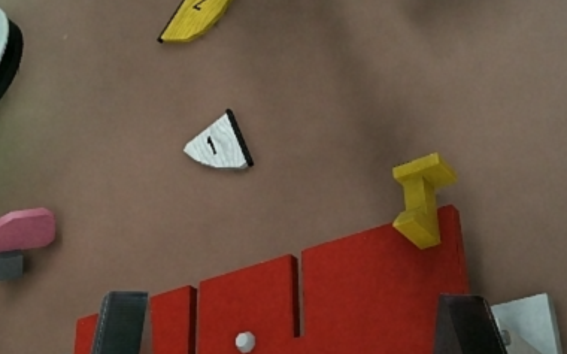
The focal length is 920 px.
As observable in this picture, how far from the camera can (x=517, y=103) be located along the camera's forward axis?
62.9 cm

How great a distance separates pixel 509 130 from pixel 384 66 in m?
0.126

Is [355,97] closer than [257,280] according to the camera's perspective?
No

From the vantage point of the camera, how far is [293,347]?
530 mm

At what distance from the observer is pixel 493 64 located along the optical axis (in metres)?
0.654

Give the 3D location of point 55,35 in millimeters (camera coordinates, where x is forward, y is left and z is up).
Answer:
(996, 247, 154)

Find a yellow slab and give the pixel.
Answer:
[203,0]

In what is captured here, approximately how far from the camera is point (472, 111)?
2.121ft

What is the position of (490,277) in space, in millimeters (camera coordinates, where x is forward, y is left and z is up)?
(584, -129, -63)

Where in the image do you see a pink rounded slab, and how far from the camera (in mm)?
(36, 229), 827 mm

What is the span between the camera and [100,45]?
939mm

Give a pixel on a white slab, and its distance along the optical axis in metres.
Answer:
[224,141], 0.766 metres

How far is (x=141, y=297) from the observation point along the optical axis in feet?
0.470

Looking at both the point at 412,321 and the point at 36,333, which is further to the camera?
the point at 36,333

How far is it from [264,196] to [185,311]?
158 millimetres

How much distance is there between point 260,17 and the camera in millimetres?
817

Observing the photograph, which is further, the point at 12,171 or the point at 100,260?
the point at 12,171

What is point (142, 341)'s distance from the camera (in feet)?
0.447

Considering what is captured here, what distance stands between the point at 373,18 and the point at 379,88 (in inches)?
2.70

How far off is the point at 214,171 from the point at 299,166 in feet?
0.283
